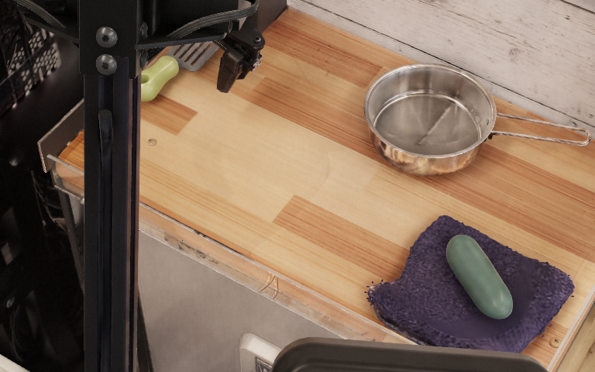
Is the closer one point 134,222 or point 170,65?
point 134,222

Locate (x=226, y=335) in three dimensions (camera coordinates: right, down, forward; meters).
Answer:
(-0.058, 0.121, 0.999)

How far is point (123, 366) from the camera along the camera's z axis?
0.575 m

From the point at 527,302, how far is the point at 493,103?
0.169 m

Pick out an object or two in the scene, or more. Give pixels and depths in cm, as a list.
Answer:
- green spatula (166, 67): 96.9 cm
- green pickle (464, 265): 83.1 cm
- silver pot (434, 118): 95.7 cm

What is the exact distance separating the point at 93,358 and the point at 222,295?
38.1 cm

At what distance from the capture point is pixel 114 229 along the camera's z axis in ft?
1.796

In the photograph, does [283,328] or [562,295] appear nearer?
[562,295]

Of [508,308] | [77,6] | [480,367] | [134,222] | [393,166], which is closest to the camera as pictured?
[480,367]

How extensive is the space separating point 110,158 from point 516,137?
17.59 inches

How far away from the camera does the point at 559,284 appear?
0.846 meters

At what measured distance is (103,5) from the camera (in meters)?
0.508

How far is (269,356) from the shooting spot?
962 mm

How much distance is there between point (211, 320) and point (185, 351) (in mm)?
82

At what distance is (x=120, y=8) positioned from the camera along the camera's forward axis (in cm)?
50.8

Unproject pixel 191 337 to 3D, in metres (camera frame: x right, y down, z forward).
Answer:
(-0.089, 0.128, 1.039)

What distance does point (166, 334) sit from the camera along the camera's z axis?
41.85 inches

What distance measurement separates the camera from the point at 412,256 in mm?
858
